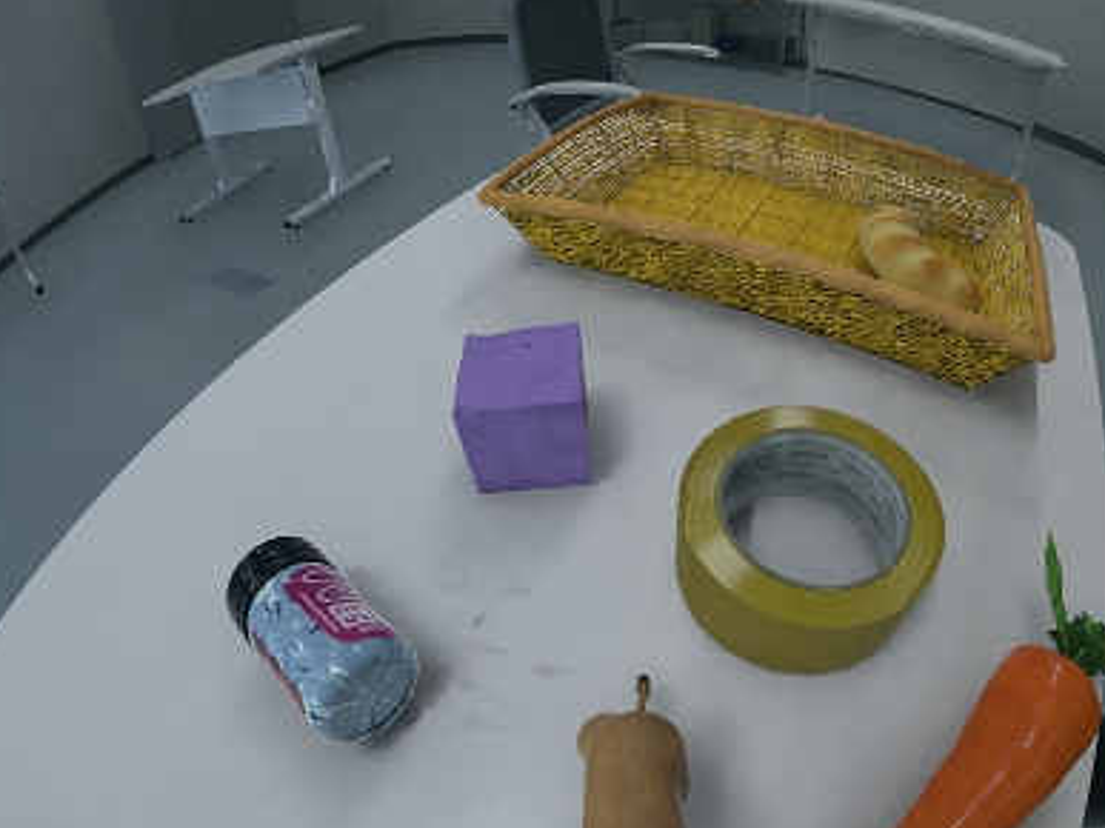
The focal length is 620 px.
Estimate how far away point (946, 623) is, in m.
0.254
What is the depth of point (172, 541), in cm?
28.7
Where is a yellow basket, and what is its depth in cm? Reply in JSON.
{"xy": [680, 204], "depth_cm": 49.7}
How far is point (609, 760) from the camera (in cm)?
15.7
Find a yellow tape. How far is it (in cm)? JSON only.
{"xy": [906, 535], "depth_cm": 23.0}
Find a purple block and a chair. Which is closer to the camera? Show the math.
Purple block: pixel (503, 432), depth ≈ 27.2 cm
Chair: pixel (541, 38), depth ≈ 114.4 cm
Comparison: 27.2 < 114.4
Closer to the camera: purple block
